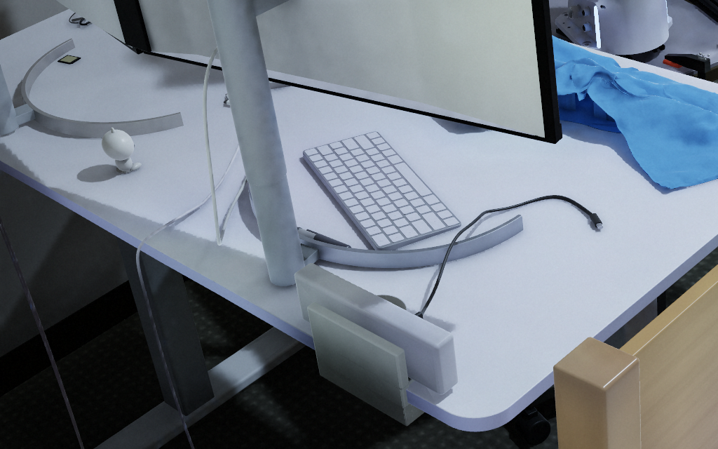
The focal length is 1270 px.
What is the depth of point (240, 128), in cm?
140.2
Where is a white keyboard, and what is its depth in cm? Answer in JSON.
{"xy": [369, 202], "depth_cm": 162.9}
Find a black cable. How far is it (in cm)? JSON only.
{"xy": [593, 217], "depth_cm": 153.4}
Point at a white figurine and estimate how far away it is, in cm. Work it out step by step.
Pixel: (124, 145)
Edge pixels: (108, 131), (133, 169)
Apparent span = √((133 − 108)² + (169 − 131)²) = 45 px
Real span ≈ 6.5 cm
Depth = focal length × real span / apparent span = 1270 × 6.5 / 45 = 183.4 cm
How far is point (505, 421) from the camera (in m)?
1.294
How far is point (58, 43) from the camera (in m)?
2.214
